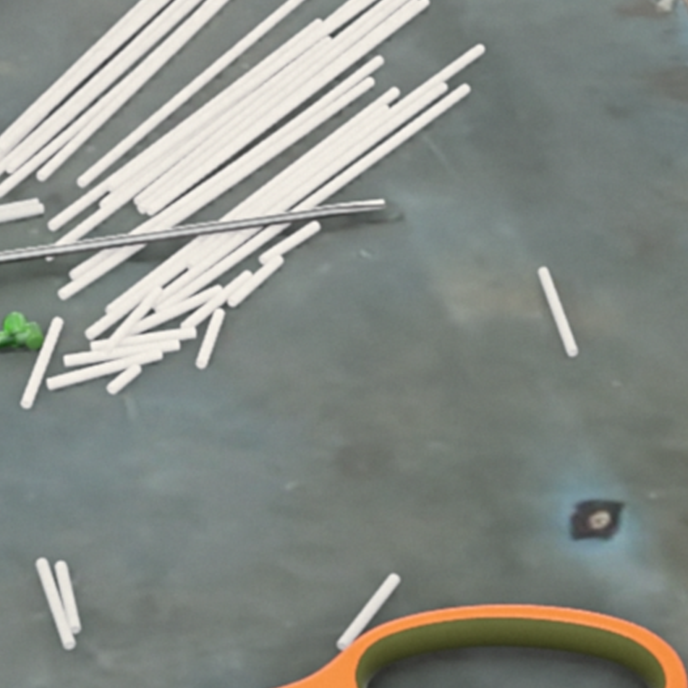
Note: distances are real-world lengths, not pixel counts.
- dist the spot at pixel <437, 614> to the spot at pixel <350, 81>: 219 mm
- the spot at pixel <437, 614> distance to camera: 593 mm
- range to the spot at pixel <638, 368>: 676 mm
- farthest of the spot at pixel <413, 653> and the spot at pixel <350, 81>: the spot at pixel <350, 81>
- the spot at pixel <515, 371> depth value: 675 mm
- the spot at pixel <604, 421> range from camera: 660 mm
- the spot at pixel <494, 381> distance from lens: 672 mm
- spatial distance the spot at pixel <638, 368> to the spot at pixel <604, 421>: 22 mm
